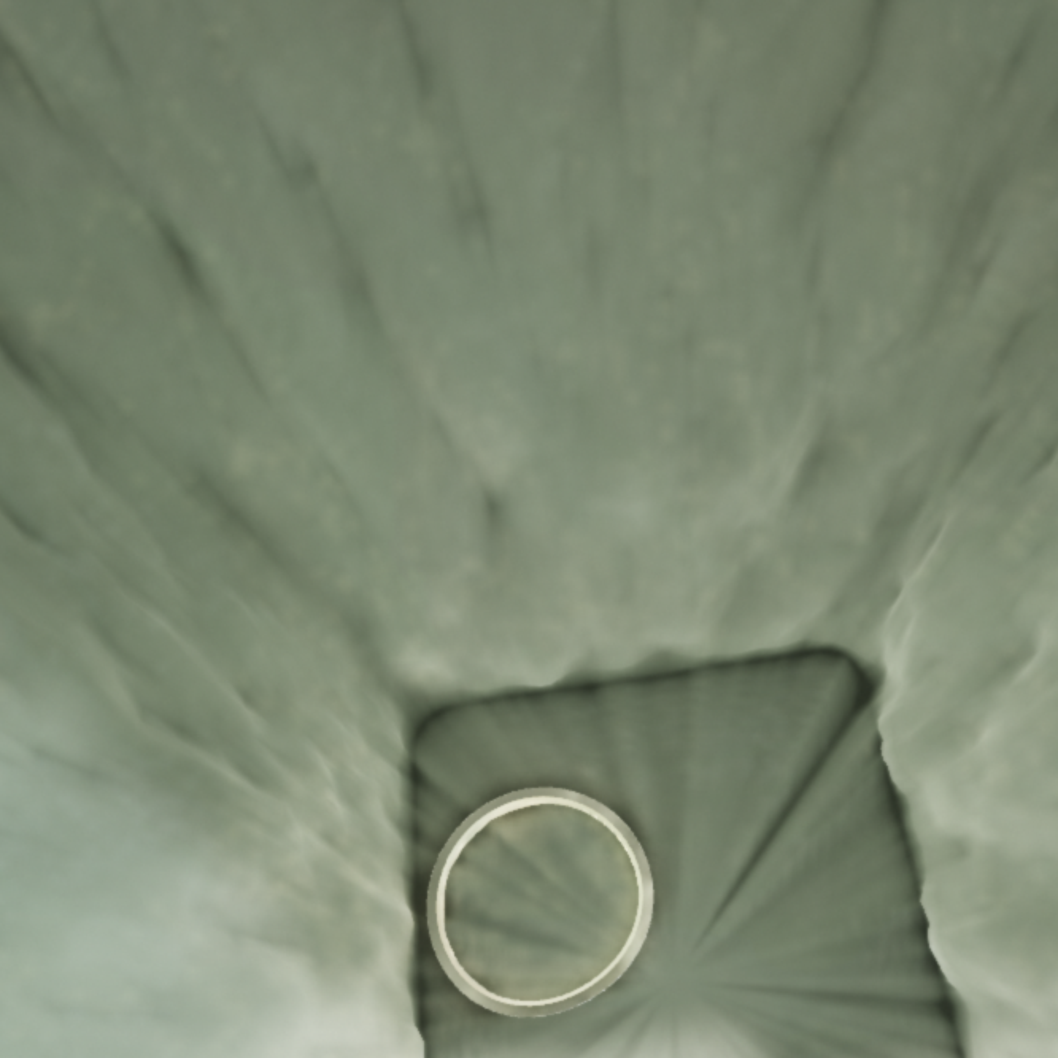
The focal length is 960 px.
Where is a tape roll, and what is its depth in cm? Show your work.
Pixel: (444, 955)
Edge pixels: (540, 788), (540, 1016)
Span in pixels = 1016 - 788 = 228 px
True span ≈ 8.3 cm
Distance = focal length * true span / span in pixels = 960 * 8.3 / 228 = 34.9 cm
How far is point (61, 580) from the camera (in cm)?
21.2
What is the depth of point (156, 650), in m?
0.244
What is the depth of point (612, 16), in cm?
17.6
